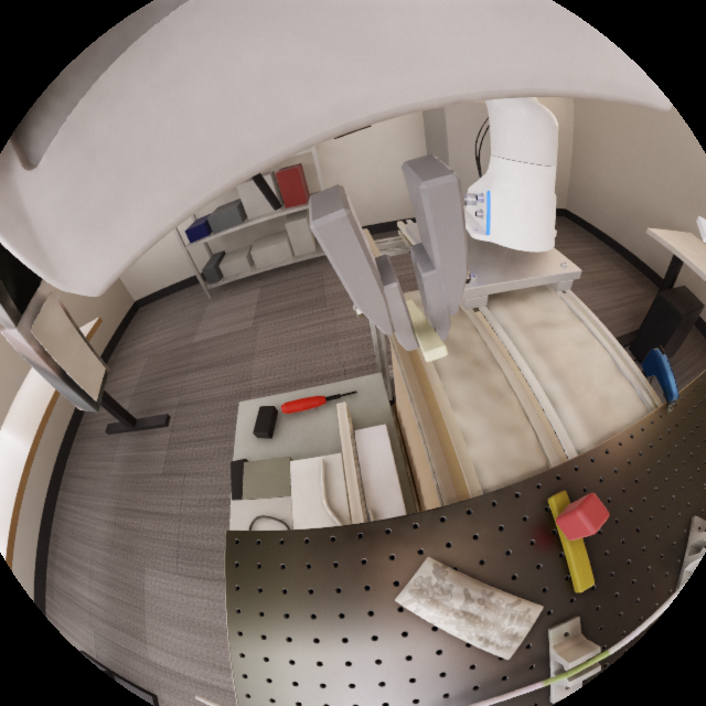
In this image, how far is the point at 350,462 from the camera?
0.558m

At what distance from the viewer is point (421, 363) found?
13.99 inches

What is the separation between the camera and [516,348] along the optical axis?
0.347 meters

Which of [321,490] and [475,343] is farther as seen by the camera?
[321,490]

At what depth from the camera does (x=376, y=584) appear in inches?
7.14

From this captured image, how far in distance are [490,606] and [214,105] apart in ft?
0.986

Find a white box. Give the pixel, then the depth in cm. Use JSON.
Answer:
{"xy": [305, 471], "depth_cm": 56.0}

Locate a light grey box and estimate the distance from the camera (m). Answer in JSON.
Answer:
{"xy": [277, 505], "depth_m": 0.513}

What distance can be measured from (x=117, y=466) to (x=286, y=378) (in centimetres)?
125.3

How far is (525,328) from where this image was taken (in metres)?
0.368

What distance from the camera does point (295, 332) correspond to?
5.527ft

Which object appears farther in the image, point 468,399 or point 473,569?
point 468,399

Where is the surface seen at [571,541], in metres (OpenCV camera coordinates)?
(0.194, 0.166, 0.152)

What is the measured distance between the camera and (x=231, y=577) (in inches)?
7.62

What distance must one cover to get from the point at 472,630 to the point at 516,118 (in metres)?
0.563

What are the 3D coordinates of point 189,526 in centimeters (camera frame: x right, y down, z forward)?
(-73.4, 77.9, 93.1)

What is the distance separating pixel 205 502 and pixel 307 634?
1.146 metres

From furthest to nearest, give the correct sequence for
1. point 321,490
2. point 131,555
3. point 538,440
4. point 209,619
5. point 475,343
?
point 131,555, point 209,619, point 321,490, point 475,343, point 538,440

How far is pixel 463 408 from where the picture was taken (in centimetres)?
30.1
